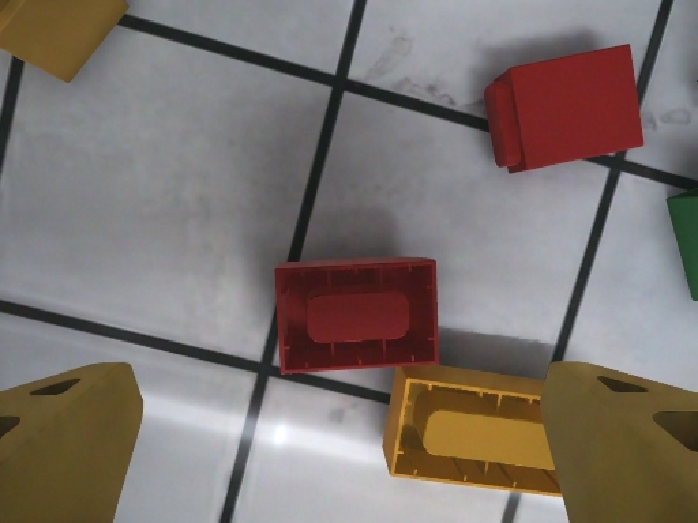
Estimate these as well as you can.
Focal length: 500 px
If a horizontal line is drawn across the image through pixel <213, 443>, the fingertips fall above it.
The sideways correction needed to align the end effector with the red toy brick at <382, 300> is 1.1 centimeters to the right.
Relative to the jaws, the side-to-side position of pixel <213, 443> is 4.6 centimeters to the left.
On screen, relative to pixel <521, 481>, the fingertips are higher.
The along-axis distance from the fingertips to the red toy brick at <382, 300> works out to 5.0 centimeters.
